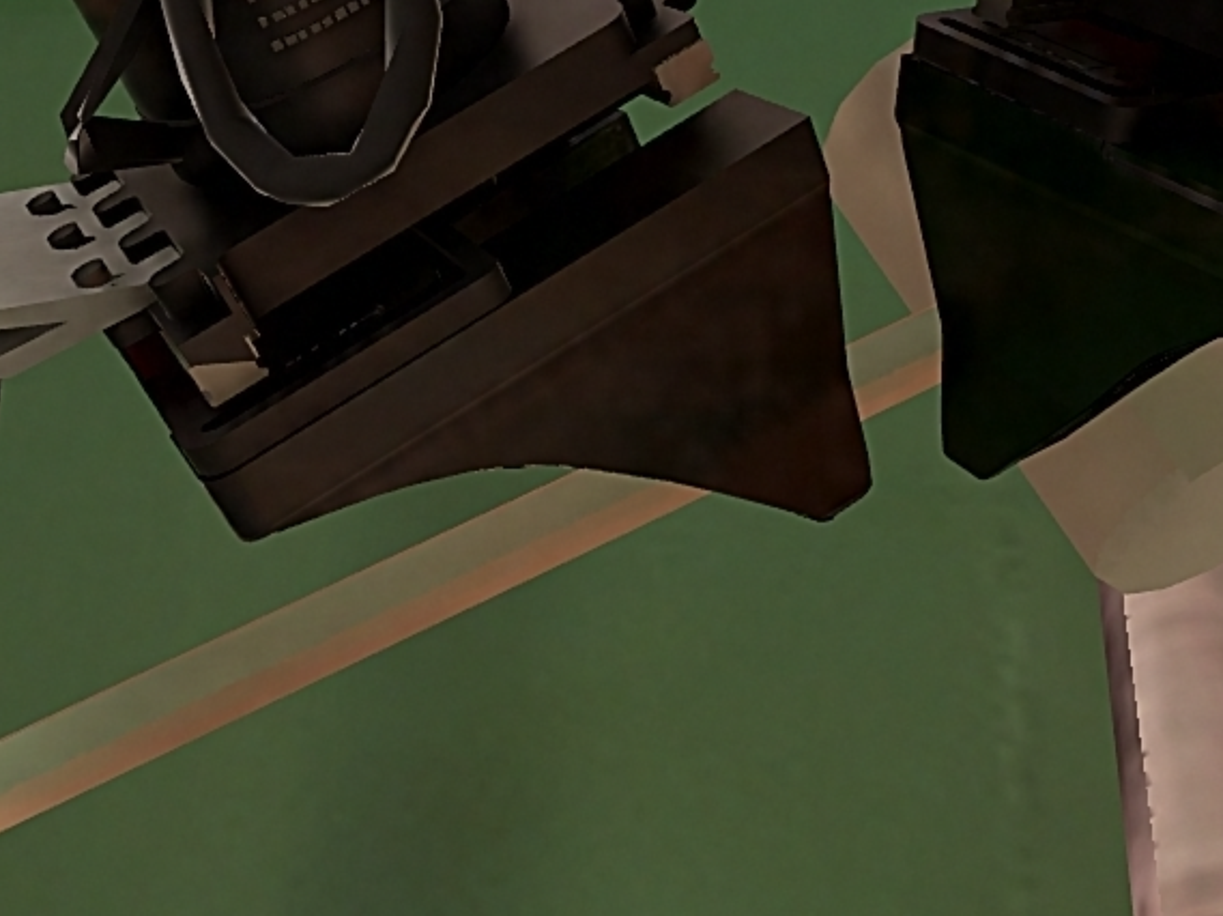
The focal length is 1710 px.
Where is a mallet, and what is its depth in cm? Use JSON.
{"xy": [162, 712], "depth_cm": 28.6}
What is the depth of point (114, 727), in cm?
28.5
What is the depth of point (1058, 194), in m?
0.25
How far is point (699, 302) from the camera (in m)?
0.25
